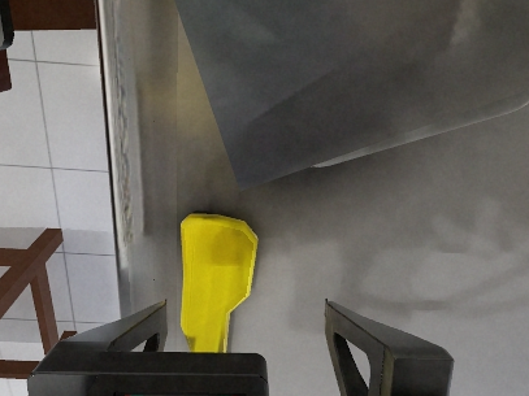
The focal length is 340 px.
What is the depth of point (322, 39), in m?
0.123
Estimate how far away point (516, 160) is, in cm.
20.6
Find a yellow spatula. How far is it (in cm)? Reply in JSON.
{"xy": [211, 256], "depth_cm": 21.8}
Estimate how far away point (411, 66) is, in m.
0.127
